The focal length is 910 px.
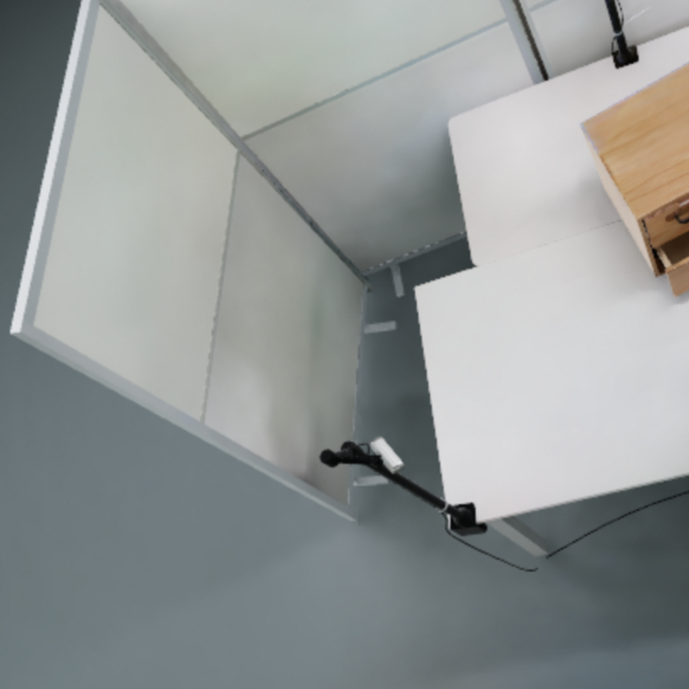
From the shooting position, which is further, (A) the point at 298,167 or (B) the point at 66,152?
(A) the point at 298,167

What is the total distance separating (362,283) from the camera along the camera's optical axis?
382.7cm

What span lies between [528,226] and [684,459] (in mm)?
886

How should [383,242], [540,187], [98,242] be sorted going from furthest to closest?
1. [383,242]
2. [540,187]
3. [98,242]

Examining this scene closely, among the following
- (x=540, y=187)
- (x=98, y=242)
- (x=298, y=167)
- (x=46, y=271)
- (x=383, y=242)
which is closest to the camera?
(x=46, y=271)

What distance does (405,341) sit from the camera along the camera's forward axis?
12.319 feet

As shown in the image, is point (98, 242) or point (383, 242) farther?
point (383, 242)

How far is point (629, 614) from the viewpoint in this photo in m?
2.950

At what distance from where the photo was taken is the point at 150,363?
251.1cm

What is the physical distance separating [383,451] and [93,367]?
85.7cm

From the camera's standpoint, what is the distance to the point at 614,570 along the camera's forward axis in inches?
119.18

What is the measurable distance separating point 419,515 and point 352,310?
87.1 cm

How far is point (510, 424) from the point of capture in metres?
2.587

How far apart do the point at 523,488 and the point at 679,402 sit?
18.95 inches

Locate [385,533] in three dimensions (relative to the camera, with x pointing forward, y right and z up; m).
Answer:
(3.463, 0.158, -0.725)

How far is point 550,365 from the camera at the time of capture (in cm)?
260.1

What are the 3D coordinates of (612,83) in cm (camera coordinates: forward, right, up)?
(288.0, 84.8, 82.5)

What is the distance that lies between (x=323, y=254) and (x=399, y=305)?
18.52 inches

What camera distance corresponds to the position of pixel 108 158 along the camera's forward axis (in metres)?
2.464

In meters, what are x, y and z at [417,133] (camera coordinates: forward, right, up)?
(3.162, 0.253, 0.722)

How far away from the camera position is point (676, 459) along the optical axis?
7.665ft

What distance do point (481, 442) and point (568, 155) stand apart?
3.143ft

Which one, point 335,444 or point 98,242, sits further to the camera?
point 335,444
